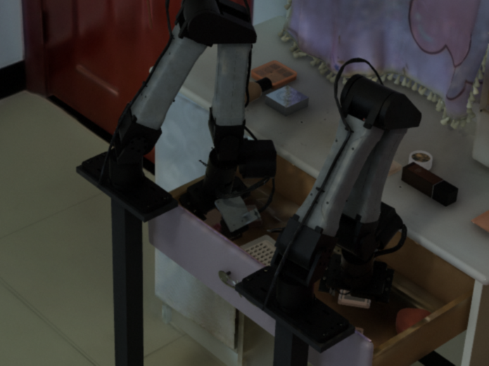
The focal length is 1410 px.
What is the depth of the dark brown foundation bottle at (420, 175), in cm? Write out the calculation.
Actual span ≈ 4.2 cm
Edges: (414, 188), (425, 169)
Span in the image = sqrt((425 - 414)^2 + (188 - 169)^2) = 22 px
Depth = focal length * actual span / span in the image = 1410 * 4.2 / 22 = 269.2 cm
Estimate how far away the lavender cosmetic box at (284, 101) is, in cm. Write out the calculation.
Actual span ≈ 7.2 cm
Edges: (270, 108), (302, 93)
Span in the image = sqrt((302 - 270)^2 + (108 - 93)^2) = 35 px
Depth = focal length * actual span / span in the image = 1410 * 7.2 / 35 = 290.1 cm
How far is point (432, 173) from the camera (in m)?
2.668
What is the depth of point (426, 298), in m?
2.643
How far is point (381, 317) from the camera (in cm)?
259.4
